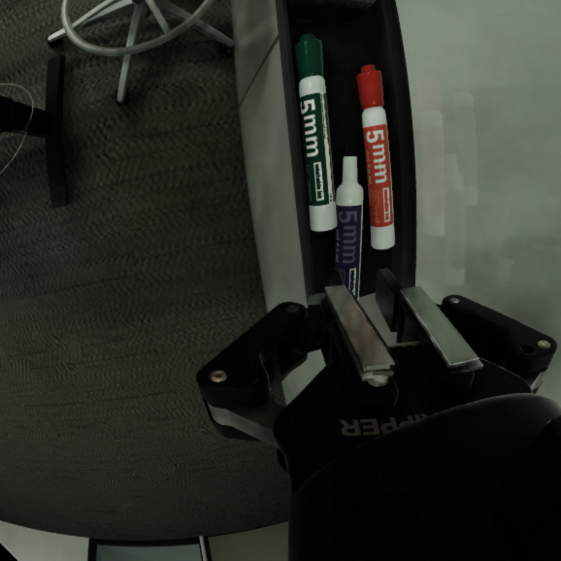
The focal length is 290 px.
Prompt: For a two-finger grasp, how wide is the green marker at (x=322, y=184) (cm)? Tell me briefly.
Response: The true width of the green marker at (x=322, y=184) is 1.5cm.

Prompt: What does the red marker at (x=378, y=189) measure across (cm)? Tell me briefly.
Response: The physical width of the red marker at (x=378, y=189) comes out to 1.5cm.

